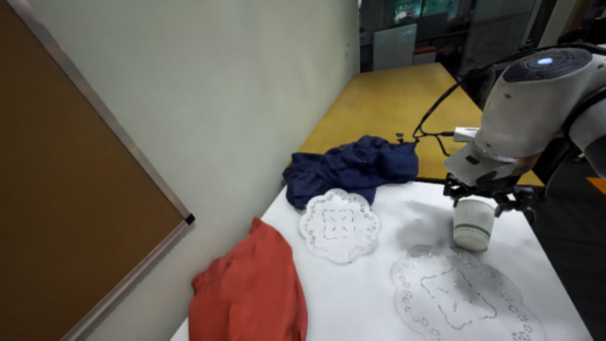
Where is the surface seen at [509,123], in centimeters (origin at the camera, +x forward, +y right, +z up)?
(27.5, 29.8, 6.7)

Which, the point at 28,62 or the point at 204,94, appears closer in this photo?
the point at 28,62

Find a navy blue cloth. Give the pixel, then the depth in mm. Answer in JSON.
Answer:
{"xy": [318, 172], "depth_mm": 750}

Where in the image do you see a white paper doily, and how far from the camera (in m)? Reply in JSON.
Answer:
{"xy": [501, 331], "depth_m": 0.354}

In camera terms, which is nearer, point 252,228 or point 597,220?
point 252,228

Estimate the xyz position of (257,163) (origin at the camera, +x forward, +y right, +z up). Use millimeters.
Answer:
(747, -179, 28)

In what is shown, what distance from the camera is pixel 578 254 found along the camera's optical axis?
41.08 inches

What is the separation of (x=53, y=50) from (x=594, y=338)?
186.2 centimetres

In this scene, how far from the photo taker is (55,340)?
29.7 centimetres

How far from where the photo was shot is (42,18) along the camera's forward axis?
0.896ft

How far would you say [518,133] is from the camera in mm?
277

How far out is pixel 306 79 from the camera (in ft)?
3.673

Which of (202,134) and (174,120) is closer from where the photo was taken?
(174,120)

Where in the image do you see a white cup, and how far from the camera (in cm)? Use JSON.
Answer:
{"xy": [468, 225], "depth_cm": 46.5}

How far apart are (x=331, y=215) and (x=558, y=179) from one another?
6.673 feet

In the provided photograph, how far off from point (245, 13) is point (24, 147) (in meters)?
0.648

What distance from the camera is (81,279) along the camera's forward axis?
319 millimetres

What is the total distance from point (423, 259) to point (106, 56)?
0.790 meters

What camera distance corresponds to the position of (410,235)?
1.780ft

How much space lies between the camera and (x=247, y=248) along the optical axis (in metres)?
0.576
